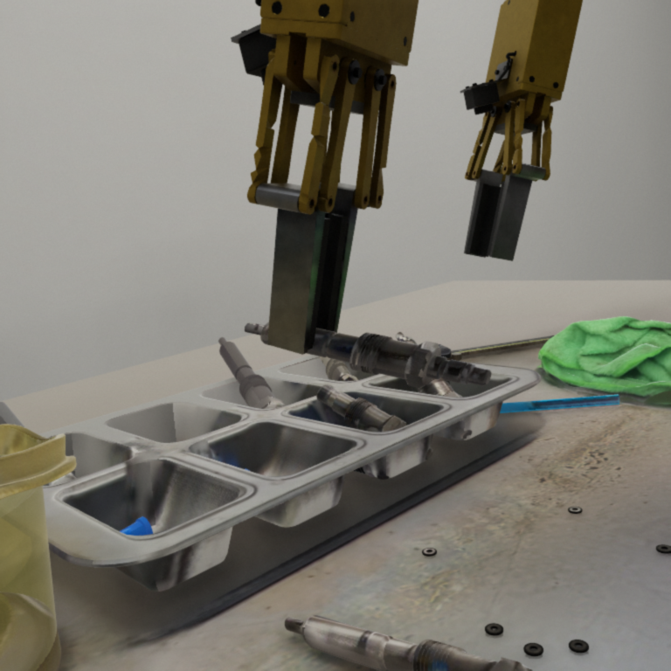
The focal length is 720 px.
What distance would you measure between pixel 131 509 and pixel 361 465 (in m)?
0.134

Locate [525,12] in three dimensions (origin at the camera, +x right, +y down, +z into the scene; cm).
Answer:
(16.5, -28.1, 62.6)

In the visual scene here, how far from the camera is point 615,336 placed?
0.616 m

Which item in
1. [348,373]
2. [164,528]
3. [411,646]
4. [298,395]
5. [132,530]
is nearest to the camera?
[411,646]

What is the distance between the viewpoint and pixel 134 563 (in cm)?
29.5

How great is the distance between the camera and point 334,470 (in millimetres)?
368

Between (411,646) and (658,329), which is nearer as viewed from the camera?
(411,646)

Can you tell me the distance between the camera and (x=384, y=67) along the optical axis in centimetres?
36.7

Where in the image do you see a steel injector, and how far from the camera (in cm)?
(418, 364), 34.5 cm

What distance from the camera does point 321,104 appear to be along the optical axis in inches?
12.25

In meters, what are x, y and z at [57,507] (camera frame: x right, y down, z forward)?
(-0.139, 0.086, 0.359)

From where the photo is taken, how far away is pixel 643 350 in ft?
1.868

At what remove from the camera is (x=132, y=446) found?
44.4 cm

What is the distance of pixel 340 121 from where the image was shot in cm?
32.8

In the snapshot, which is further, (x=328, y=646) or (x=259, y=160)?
(x=259, y=160)

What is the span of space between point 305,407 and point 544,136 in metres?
0.327

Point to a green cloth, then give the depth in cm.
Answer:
[629,363], 56.7 cm

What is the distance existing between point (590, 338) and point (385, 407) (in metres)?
0.235

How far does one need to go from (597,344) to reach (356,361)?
1.105 ft
